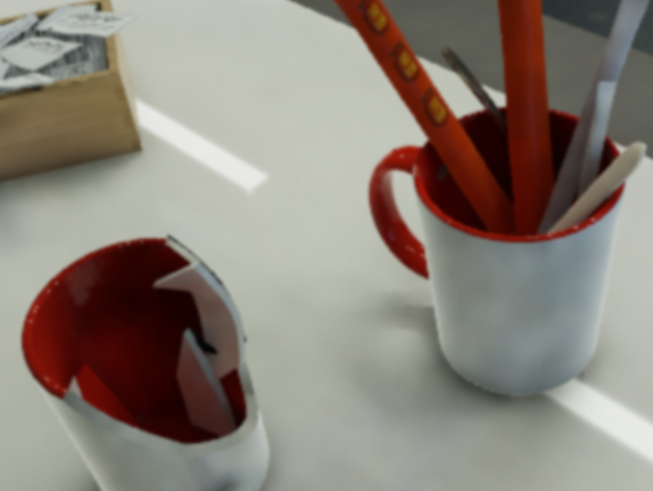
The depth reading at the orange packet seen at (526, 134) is 47.9 cm.
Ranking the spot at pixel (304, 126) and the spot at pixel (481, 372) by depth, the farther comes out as the spot at pixel (304, 126).
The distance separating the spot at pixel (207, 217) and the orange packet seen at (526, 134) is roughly 22.2 cm.
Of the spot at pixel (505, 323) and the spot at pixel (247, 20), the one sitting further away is the spot at pixel (247, 20).
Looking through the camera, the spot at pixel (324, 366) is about 53.9 cm away.
